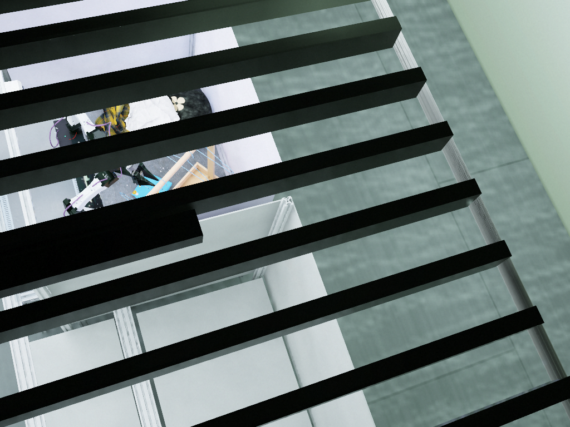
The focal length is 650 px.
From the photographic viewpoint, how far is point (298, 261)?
288.1cm

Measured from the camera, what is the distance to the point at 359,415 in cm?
258.0

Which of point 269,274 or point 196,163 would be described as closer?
point 269,274

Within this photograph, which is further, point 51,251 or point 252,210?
point 252,210

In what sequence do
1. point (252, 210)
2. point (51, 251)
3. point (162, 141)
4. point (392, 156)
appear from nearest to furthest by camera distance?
point (51, 251) < point (162, 141) < point (392, 156) < point (252, 210)

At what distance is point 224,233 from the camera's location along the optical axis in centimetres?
288.0

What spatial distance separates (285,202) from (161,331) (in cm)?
114.9

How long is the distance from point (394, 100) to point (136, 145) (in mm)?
656

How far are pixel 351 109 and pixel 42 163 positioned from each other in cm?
73.1

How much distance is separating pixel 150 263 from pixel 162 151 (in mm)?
1542

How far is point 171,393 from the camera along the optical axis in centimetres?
328.2

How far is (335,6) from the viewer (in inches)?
68.29

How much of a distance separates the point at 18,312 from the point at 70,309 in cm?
9.7

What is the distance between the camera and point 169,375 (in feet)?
10.87

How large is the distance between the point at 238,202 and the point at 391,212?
1.122ft

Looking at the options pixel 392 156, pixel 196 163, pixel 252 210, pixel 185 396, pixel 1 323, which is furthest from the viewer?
pixel 196 163

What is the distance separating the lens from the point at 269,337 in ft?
4.37

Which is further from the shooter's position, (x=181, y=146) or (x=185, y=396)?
(x=185, y=396)

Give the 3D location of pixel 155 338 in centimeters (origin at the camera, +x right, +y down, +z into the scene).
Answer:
(-67.2, 65.1, 337.2)

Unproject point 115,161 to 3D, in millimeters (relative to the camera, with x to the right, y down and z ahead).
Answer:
(-374, -115, 1434)

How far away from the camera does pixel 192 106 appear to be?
3.73m

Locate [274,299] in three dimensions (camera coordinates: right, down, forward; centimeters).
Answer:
(-5.9, 47.0, 355.2)

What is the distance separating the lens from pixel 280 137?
189.43 inches
